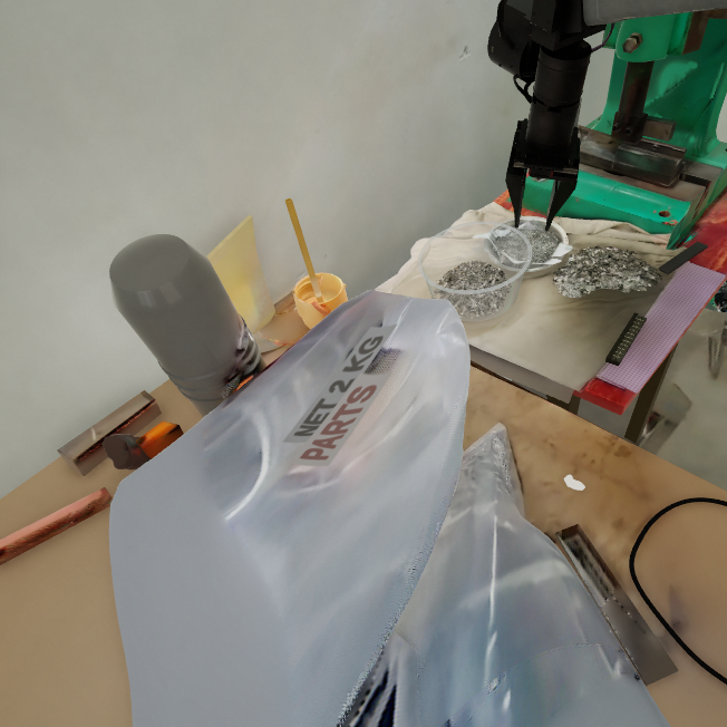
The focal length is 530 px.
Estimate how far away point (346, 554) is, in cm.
42.4
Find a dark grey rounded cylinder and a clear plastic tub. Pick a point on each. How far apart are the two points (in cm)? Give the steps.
Dark grey rounded cylinder: pixel (217, 347), depth ≈ 54.5 cm
Clear plastic tub: pixel (490, 241), depth ≈ 75.6 cm
Difference in the image plane ≈ 35.9 cm
Depth difference = 75.6 - 54.5 = 21.1 cm
Distance = √(difference in the image plane² + depth difference²) = √(35.9² + 21.1²) = 41.6 cm
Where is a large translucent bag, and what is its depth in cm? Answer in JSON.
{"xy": [283, 522], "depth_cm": 45.5}
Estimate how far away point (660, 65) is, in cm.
78.2
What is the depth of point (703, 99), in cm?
77.7
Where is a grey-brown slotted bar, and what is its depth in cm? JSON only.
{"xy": [609, 601], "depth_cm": 45.3}
